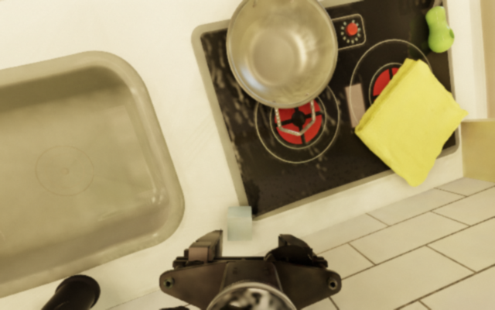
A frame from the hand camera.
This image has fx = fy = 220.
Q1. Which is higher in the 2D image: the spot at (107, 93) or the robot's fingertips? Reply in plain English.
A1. The spot at (107, 93) is higher in the 2D image.

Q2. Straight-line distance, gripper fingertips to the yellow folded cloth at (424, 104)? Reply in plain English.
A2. Around 240 millimeters to the yellow folded cloth at (424, 104).

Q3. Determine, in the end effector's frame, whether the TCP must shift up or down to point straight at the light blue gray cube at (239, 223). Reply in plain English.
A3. In the tool frame, pointing straight at the light blue gray cube at (239, 223) requires the gripper to move up.

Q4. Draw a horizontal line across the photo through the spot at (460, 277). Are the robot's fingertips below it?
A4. No.

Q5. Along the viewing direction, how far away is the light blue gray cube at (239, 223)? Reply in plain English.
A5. Maybe 202 millimeters.

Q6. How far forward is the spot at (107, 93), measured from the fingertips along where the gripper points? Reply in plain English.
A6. Still 39 millimeters.

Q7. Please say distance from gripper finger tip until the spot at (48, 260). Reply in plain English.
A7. The fingertips are 198 millimeters from the spot at (48, 260).

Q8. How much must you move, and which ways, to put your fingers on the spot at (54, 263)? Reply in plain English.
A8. Move 182 millimeters left, 22 millimeters down and 20 millimeters forward.

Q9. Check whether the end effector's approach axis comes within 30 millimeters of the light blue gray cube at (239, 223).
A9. yes

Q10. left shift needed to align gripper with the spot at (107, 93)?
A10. yes

